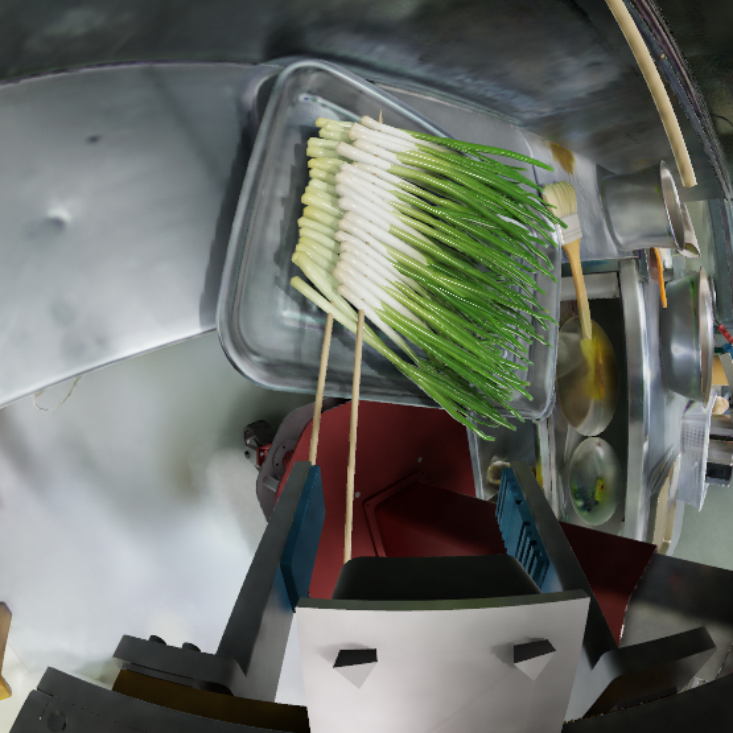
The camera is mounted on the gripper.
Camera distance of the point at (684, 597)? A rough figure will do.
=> Somewhere near 35 cm.
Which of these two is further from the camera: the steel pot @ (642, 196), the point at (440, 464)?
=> It would be the point at (440, 464).
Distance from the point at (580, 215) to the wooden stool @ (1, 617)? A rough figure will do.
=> They're about 128 cm apart.
